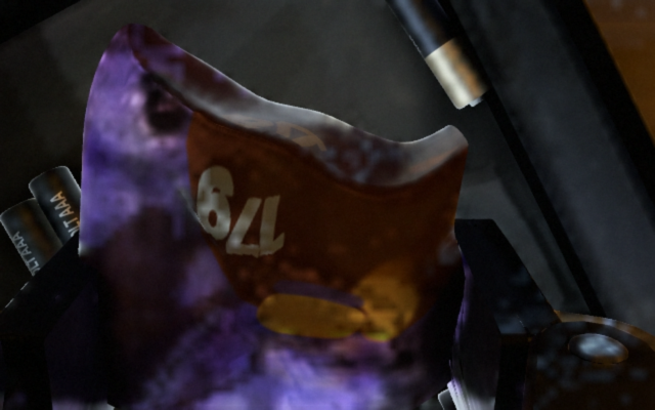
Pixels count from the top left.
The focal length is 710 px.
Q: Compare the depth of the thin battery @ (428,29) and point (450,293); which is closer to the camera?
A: It looks like point (450,293) is nearer.
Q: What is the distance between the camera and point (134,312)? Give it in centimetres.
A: Looks like 8.7 cm.
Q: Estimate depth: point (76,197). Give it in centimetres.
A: Close to 17.2 cm.
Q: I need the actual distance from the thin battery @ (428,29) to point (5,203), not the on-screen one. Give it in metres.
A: About 0.113 m.
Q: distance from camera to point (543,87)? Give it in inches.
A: Maybe 5.9 in.
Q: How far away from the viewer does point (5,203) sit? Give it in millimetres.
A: The camera is 179 mm from point (5,203).
